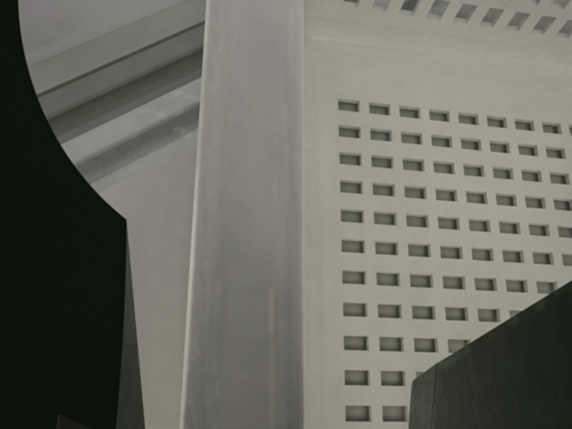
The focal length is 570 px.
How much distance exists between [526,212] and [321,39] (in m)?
0.105

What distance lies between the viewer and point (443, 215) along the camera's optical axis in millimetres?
216

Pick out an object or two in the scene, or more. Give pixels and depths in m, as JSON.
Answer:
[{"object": "white plastic basket", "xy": [313, 54], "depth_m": 0.226}]

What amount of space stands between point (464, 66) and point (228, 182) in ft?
0.591

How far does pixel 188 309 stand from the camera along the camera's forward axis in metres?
0.089

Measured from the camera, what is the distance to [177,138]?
0.230 metres

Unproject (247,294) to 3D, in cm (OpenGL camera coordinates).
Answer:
(-0.6, -1.2, -8.4)

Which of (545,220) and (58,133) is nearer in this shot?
(545,220)

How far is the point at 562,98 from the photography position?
0.245 meters

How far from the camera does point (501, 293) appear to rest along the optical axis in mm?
210

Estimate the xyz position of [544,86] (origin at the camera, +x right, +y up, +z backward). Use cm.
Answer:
(11.0, 5.5, -24.5)

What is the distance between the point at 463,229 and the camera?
0.707 ft

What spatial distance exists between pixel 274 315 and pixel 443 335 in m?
0.133

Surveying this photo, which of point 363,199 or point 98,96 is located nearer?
point 363,199

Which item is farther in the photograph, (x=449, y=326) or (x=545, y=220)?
(x=545, y=220)

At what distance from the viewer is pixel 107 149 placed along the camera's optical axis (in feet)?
0.732

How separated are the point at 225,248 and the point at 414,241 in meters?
0.136

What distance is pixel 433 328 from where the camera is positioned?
20.1 centimetres
